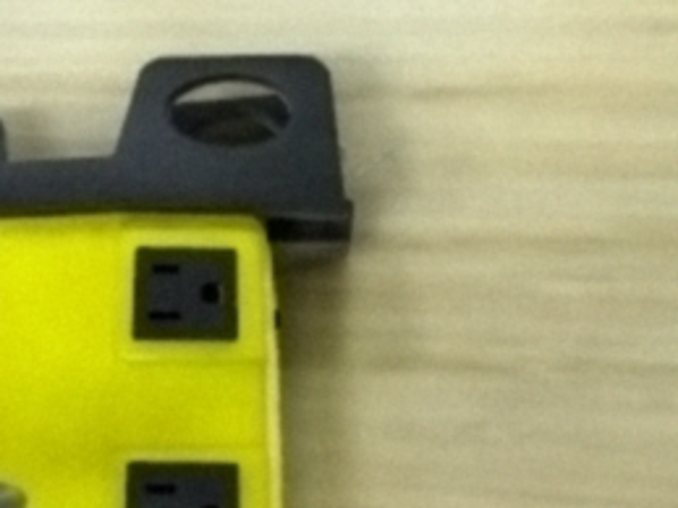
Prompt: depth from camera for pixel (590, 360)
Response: 28.6 centimeters

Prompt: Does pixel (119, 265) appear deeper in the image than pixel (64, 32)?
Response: No

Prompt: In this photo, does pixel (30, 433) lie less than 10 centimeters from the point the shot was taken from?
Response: No

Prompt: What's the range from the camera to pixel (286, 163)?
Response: 26.5 centimeters

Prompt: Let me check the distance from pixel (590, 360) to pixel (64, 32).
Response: 20.9 centimeters

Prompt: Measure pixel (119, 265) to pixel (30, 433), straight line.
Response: 4.9 centimeters

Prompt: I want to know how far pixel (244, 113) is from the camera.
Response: 30.4 centimeters

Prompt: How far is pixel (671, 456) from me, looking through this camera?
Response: 27.7 centimeters

